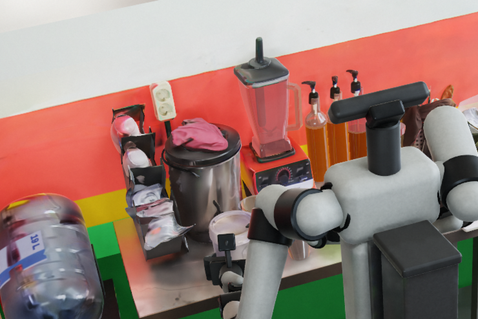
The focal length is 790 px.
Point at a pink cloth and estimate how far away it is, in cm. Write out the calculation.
Position in the image: (199, 129)
Endpoints: (170, 134), (222, 134)
Apparent size = 222 − 170 = 52 px
Real size ≈ 14.6 cm
Depth = focal length × real size ÷ apparent size = 790 × 14.6 ÷ 52 = 221.8 cm
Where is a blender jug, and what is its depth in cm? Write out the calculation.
Position in the image: (263, 118)
Endpoints: (248, 118), (301, 106)
Apparent size = √((301 − 248)² + (118 − 106)²) = 54 px
Real size ≈ 16.4 cm
Depth = focal length × real size ÷ apparent size = 790 × 16.4 ÷ 54 = 239.9 cm
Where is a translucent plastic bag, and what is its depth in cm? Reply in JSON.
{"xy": [473, 105], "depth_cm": 247.5}
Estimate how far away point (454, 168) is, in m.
1.442
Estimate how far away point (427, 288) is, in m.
1.356
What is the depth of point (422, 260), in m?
1.335
